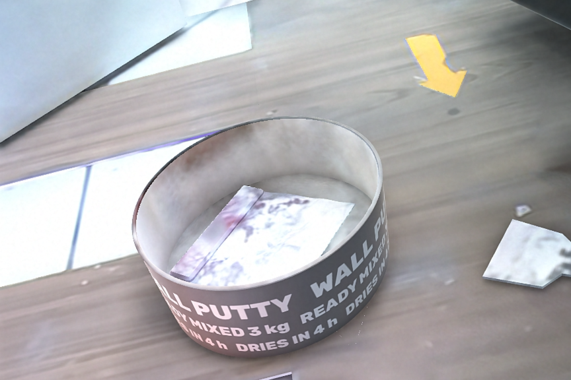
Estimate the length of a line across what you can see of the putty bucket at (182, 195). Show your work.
Real size ≈ 17.3 cm
Opposite edges: (160, 290), (382, 179)
Size in pixels = √((382 − 160)² + (290 − 179)²) = 248 px
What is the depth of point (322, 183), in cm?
56.0
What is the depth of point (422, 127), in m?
0.619
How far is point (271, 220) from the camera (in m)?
0.532
